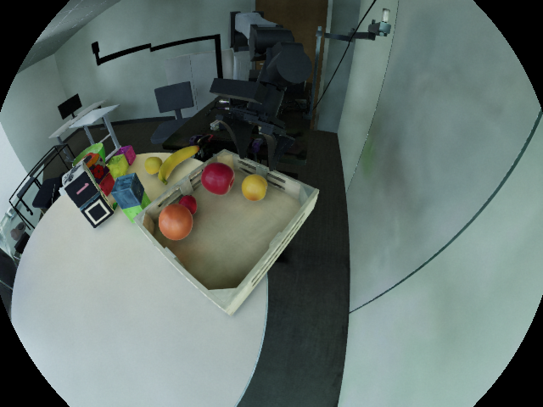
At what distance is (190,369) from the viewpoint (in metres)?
0.220

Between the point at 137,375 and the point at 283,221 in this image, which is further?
the point at 283,221

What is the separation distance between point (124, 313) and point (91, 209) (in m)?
0.276

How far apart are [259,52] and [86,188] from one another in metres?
0.485

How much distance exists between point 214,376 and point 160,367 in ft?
0.314

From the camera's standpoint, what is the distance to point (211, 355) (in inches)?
9.50

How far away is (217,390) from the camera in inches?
7.89

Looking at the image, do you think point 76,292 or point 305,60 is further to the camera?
point 76,292

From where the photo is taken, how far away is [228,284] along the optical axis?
1.065 ft

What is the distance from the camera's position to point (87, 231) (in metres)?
0.378

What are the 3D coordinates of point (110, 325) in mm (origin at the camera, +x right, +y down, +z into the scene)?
(-315, 238, 242)

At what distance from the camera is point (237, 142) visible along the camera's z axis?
38.5cm

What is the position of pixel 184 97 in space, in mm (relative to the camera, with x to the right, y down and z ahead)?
(-889, -1088, 1679)

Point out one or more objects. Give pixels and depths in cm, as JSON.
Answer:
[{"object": "blue block", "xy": [130, 187], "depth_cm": 33.6}, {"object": "swivel chair", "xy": [177, 96], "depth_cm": 165.3}, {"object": "yellow orange fruit", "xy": [249, 187], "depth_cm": 42.0}, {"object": "toy cube", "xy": [95, 212], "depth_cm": 36.7}, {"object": "red apple", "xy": [218, 175], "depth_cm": 41.4}]

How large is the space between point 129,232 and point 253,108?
40.0cm

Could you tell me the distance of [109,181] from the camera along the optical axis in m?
0.471

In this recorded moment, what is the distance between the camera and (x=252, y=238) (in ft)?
1.282

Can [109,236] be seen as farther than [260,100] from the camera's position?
Yes
